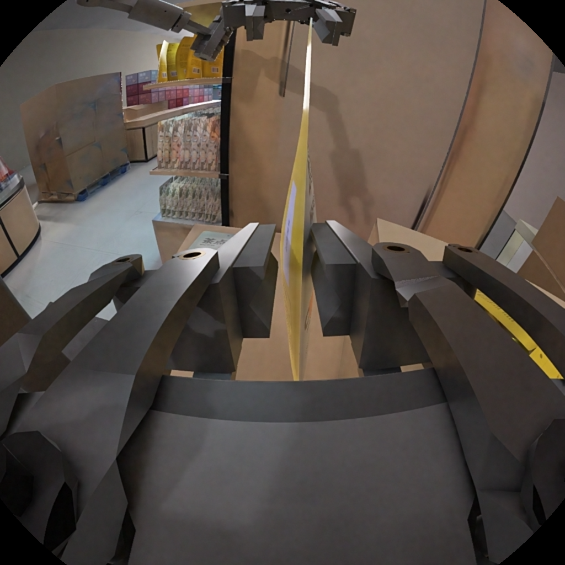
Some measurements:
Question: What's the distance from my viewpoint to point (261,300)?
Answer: 7 cm.

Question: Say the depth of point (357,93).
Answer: 60 cm, roughly.

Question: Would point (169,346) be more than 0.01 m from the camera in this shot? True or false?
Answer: True

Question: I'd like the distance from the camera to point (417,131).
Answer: Depth: 64 cm.

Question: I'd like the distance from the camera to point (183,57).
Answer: The depth is 57 cm.

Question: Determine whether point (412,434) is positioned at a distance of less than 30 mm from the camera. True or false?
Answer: True

